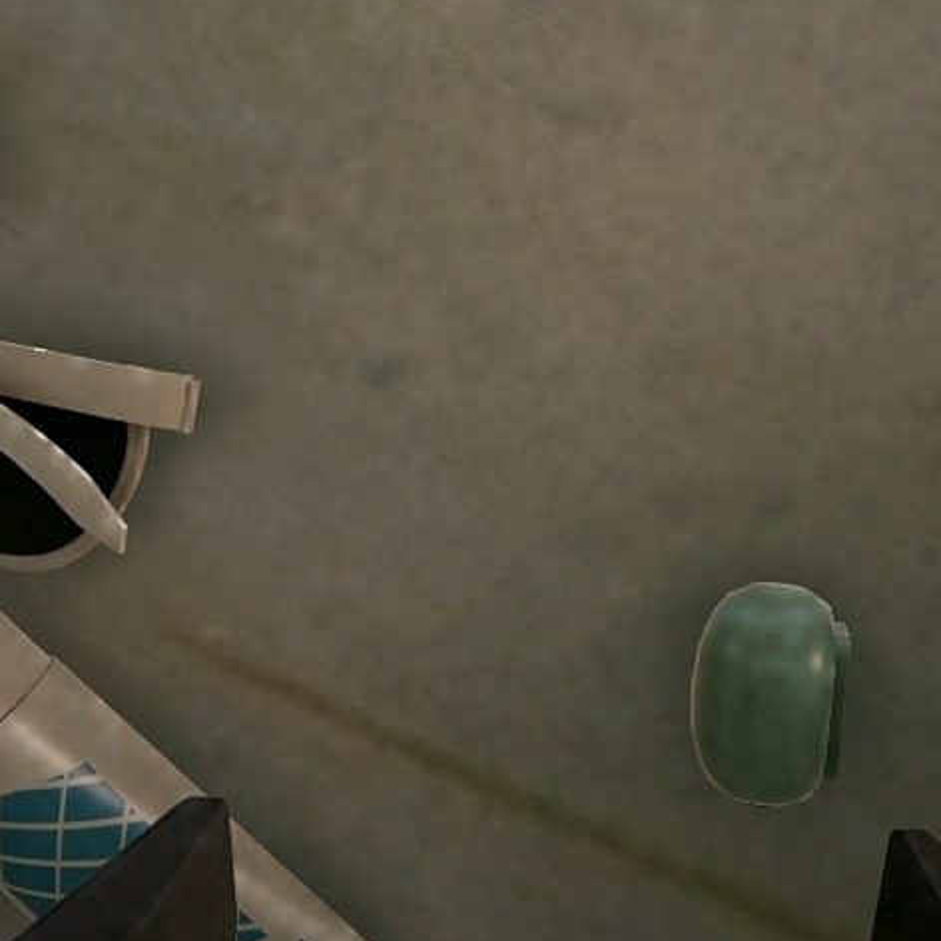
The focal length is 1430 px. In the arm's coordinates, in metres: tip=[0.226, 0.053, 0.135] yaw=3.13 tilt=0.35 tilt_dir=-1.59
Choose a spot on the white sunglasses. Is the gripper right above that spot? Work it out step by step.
White sunglasses: pixel (28, 433)
Going straight down, the gripper lands at: (571, 512)
Offset right in the image ≈ -0.084 m
Offset up in the image ≈ 0.013 m
Image right, in the arm's axes = (cos(yaw), sin(yaw)) = (cos(3.13), sin(3.13)) = (-1.000, 0.012)
Image up, in the arm's axes = (-sin(yaw), cos(yaw)) = (-0.012, -1.000)
Move = offset right · image right + offset up · image up = -0.084 · (-1.000, 0.012) + 0.013 · (-0.012, -1.000) = (0.084, -0.014) m
New position = tip + move = (0.226, 0.053) + (0.084, -0.014) = (0.310, 0.039) m
Length of the move = √(0.084² + (-0.014)²) = 0.085 m
Lined up (within 0.02 m)? 0.085 ≥ 0.02, so no
